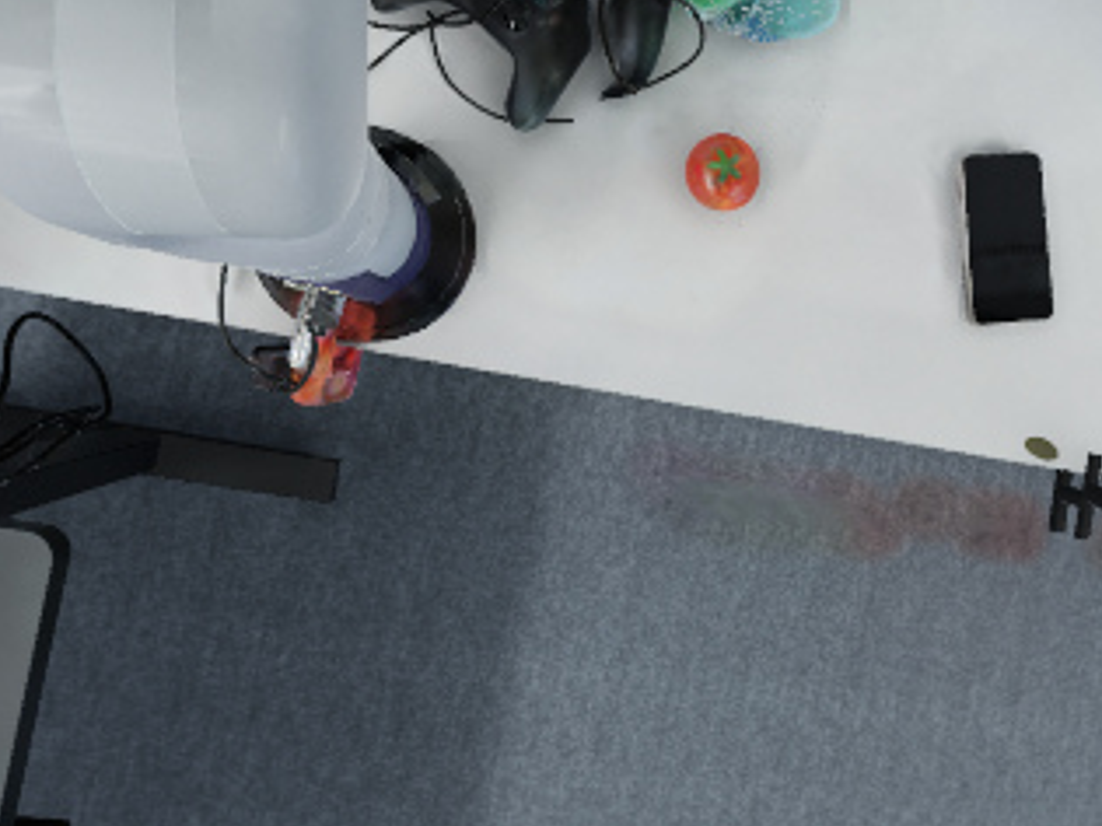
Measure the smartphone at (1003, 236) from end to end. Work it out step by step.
True size ≈ 15.1 cm
Edges: (997, 154), (1011, 325)
Size in the image = √((1011 - 997)² + (325 - 154)²) = 172 px
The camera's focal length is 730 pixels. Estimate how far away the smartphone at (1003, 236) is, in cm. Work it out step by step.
Depth = focal length · true size / size in the image = 730 · 15.1 / 172 = 64.1 cm
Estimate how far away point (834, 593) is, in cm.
141.8
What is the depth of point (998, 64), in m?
0.65
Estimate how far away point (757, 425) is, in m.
1.38
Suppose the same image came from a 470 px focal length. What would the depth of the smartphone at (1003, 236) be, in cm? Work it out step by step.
Depth = focal length · true size / size in the image = 470 · 15.1 / 172 = 41.3 cm
